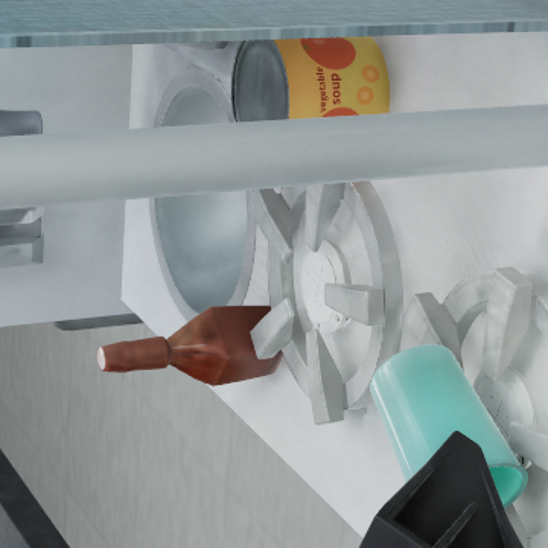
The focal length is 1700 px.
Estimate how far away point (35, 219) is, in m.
1.107
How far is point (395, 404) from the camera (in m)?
0.708
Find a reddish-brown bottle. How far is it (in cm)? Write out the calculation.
Position in the image: (210, 353)
Opposite edges: (99, 367), (250, 339)
Apparent span = √((250 - 99)² + (367 - 339)²) = 154 px
Actual span ≈ 8.4 cm
Distance from the camera = focal length × actual span / apparent span = 1700 × 8.4 / 154 = 92.7 cm
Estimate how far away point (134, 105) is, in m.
1.113
